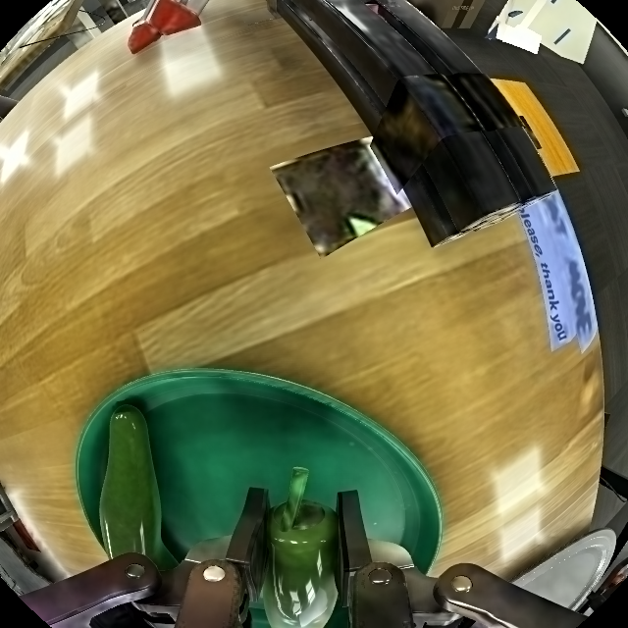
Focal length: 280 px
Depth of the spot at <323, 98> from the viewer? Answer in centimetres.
~11.4 centimetres.
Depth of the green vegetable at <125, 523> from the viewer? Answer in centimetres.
~7.8 centimetres.
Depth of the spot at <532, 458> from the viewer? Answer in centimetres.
~11.2 centimetres.
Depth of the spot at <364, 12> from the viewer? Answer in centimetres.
~6.9 centimetres.
